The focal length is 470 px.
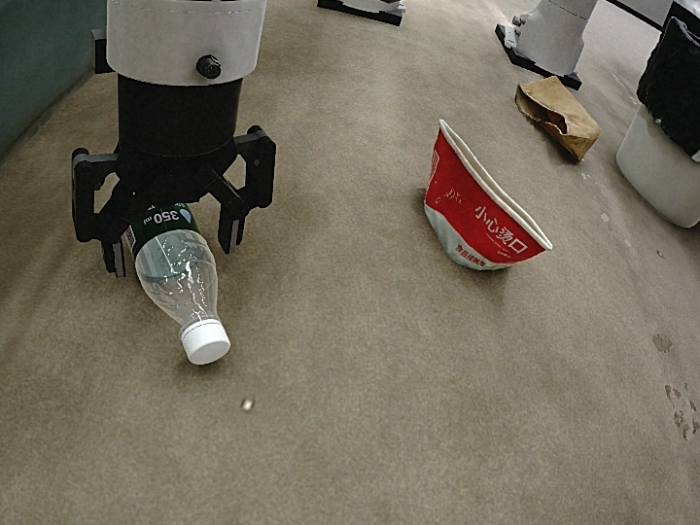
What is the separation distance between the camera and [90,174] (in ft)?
0.804

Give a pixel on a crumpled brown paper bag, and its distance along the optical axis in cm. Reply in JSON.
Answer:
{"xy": [568, 119], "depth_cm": 66.3}

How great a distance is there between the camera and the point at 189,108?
9.02 inches

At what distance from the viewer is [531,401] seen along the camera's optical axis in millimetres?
376

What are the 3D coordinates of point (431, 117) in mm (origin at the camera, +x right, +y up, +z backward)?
(118, 206, -639)

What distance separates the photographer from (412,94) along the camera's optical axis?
2.204 feet

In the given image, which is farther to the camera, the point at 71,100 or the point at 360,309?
the point at 71,100

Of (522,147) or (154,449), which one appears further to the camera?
(522,147)

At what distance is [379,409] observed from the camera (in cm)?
33.8

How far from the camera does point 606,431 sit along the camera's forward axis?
1.227 feet

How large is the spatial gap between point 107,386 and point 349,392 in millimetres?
179

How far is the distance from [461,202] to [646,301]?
11.44 inches

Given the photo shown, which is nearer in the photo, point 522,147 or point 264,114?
point 264,114

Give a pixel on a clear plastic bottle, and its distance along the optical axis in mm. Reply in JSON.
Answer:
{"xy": [182, 286], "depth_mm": 304}

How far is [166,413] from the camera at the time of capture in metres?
0.293

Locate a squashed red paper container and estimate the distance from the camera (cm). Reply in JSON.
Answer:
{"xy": [499, 238], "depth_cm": 42.5}

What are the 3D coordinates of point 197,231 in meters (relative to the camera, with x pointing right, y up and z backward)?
(-0.115, 0.024, -0.342)

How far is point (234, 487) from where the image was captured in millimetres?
274

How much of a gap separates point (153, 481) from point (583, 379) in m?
0.384

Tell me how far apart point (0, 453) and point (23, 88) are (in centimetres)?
36.3
